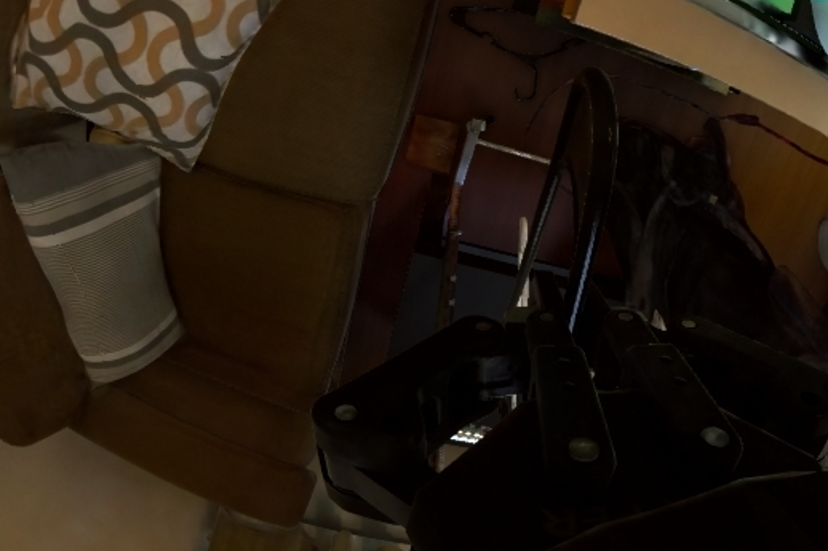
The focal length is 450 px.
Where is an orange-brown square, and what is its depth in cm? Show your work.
Pixel: (429, 139)
Opposite edges: (426, 167), (438, 119)
Size in the image = √((438 − 426)² + (167 − 119)²) = 49 px
Physical size ≈ 13.7 cm
Depth = focal length × physical size ÷ size in the image = 450 × 13.7 ÷ 49 = 125.8 cm
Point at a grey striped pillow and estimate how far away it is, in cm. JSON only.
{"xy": [71, 186], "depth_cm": 57.7}
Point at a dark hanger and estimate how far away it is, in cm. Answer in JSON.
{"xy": [587, 163], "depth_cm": 12.7}
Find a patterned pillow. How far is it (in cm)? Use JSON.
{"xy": [154, 29], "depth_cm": 50.3}
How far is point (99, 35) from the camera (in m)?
0.472
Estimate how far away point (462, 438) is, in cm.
47.2
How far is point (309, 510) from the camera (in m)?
1.130
